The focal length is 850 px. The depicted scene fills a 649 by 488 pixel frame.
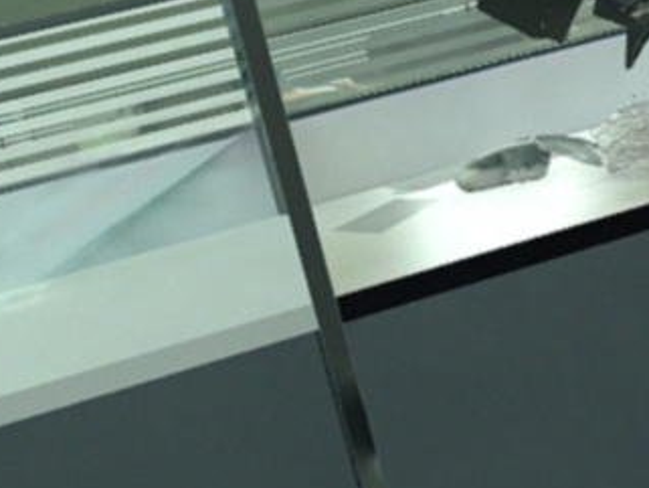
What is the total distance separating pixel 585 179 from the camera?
955 mm

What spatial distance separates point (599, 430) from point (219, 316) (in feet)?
2.690

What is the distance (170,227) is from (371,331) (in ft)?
1.093

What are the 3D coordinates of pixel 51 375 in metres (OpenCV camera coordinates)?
(-0.232, 0.111, 0.779)

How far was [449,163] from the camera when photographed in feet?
4.172

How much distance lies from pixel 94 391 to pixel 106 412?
0.551 m

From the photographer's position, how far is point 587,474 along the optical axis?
1.393 m

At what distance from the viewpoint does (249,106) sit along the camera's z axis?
1.226 meters

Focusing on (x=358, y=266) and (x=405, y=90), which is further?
(x=405, y=90)

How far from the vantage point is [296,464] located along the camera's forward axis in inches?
52.73

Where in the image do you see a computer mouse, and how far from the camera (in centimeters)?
(486, 167), 103.3 centimeters

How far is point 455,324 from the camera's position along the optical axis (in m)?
1.322

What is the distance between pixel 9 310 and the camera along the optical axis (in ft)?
3.632

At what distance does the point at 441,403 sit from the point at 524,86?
509mm

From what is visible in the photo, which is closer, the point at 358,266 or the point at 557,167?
the point at 358,266

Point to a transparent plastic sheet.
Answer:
(563, 146)

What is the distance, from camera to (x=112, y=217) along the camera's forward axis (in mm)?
1242

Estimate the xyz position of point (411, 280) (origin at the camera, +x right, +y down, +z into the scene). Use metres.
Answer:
(0.079, 0.033, 0.774)
